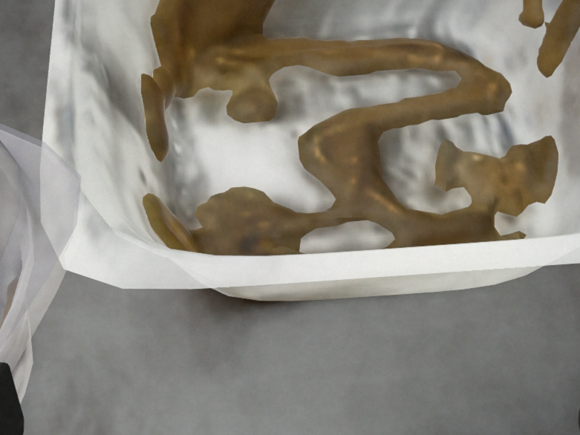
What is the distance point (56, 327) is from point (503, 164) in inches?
4.49

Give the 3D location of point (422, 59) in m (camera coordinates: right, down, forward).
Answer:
(0.035, -0.042, 0.203)

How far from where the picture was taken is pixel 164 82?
7.22 inches

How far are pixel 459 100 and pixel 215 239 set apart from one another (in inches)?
2.84

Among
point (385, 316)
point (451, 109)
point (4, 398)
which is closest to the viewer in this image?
point (4, 398)

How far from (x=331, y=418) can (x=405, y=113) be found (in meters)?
0.079

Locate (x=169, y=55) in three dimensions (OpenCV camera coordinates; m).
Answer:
(-0.030, -0.041, 0.190)

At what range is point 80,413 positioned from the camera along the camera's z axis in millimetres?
162

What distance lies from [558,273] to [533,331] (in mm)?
16

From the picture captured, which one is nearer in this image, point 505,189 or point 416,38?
point 505,189

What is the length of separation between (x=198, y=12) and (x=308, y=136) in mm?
45

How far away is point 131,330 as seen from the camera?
17.1cm

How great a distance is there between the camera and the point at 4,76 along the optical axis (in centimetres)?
20.9

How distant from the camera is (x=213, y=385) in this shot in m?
0.165

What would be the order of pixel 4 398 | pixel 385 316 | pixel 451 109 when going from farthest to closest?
pixel 451 109, pixel 385 316, pixel 4 398

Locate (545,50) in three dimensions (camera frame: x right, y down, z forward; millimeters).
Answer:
(61, -40, 186)

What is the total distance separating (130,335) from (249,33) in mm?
90

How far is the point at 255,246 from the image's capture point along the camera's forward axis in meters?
0.177

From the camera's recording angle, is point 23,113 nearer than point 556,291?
No

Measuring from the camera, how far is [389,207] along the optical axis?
0.180 m

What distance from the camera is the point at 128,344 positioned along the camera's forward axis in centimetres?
17.0

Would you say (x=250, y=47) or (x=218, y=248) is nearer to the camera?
(x=218, y=248)

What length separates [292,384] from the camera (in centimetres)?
16.5
